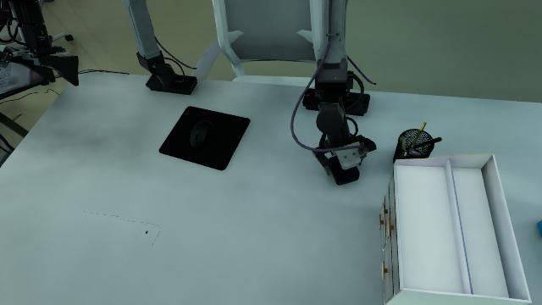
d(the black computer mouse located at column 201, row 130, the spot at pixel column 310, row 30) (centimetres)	60.8
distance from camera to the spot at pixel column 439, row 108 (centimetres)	87.9
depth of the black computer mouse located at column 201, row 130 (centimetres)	95.8
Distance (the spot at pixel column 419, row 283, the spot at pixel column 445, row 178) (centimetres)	19.7
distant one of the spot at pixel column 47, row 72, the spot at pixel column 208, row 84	spot at pixel column 208, row 84
